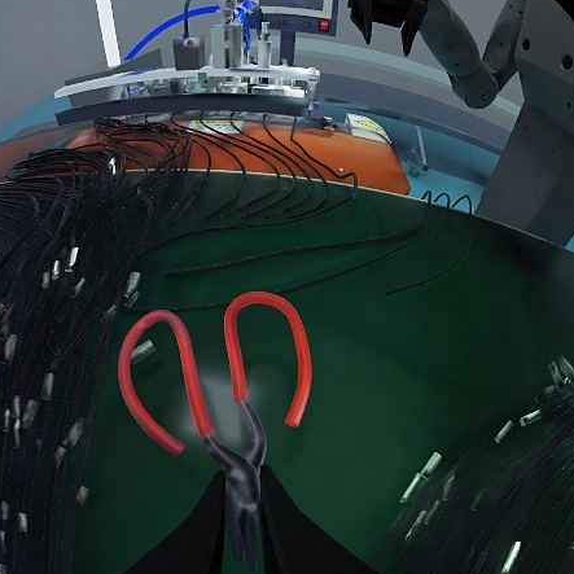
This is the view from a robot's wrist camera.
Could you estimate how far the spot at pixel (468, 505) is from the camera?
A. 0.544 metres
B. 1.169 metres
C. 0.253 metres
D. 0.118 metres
D
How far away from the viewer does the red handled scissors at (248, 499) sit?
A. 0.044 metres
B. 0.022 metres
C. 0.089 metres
C
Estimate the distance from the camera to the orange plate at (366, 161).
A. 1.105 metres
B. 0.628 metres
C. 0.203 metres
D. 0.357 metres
D
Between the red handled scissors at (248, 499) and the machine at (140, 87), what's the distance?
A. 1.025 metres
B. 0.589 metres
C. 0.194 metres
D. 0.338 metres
B
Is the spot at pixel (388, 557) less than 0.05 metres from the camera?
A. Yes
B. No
B
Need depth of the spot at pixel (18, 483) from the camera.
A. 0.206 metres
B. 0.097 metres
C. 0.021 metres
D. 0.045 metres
B
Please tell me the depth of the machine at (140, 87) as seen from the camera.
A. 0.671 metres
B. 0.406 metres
B
